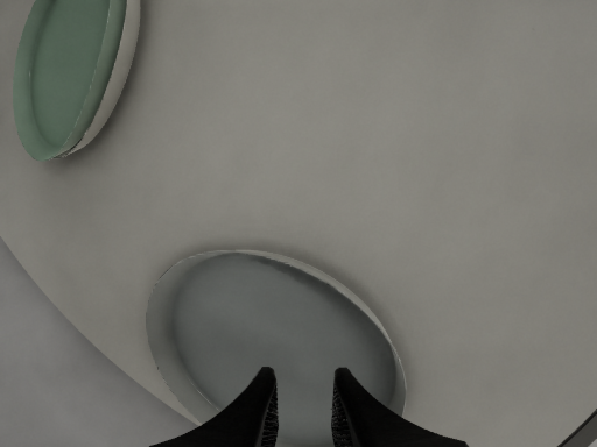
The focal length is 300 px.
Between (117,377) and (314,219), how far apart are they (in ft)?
0.935

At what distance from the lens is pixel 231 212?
0.173m

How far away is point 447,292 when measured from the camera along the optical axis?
0.144 metres

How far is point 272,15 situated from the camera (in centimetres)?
13.7

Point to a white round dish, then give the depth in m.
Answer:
(126, 54), 0.157 m

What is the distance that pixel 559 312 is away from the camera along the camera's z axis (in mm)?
124

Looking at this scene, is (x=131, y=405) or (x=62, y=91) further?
(x=131, y=405)

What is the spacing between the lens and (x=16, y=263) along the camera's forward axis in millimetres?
316

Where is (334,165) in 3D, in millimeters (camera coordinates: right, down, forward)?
(18, -29, 148)

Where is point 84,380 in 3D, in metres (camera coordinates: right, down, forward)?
(-0.226, 0.166, 0.236)

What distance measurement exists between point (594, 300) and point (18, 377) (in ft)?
1.587

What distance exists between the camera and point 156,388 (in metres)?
0.252

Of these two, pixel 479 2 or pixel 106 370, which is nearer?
pixel 479 2

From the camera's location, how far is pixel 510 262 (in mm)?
130

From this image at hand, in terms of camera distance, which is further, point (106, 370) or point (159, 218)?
point (106, 370)

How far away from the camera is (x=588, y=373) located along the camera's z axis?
0.398 feet

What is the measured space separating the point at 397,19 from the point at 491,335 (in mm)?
176

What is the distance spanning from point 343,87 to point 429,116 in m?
0.044

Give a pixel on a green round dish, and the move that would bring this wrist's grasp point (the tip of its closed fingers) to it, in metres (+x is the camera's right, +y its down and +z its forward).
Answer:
(49, 78), offset (-0.228, -0.197, 0.080)
